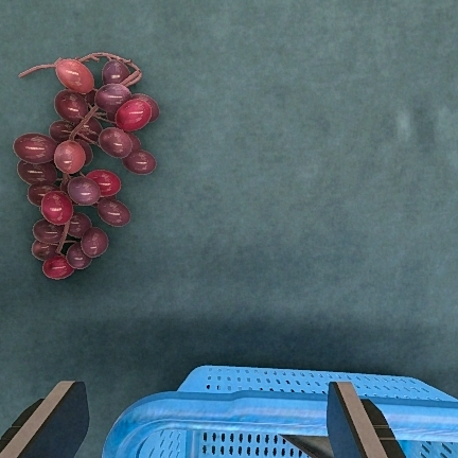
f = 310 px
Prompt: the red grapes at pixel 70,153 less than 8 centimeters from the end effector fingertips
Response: No.

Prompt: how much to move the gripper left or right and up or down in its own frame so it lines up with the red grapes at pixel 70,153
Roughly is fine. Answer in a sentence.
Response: It's 9 centimeters left and 9 centimeters up in the gripper's frame.

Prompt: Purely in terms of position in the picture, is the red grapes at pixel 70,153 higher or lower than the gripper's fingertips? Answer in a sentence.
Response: The red grapes at pixel 70,153 is higher in the picture.

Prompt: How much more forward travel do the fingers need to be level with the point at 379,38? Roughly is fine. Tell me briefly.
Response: Roughly 16 centimeters.

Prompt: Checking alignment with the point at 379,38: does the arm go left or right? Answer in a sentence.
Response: Pretty sure it's right.

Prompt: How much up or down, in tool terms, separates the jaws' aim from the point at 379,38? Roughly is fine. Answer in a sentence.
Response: Offset is 17 centimeters up.

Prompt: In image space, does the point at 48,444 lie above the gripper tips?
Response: No.

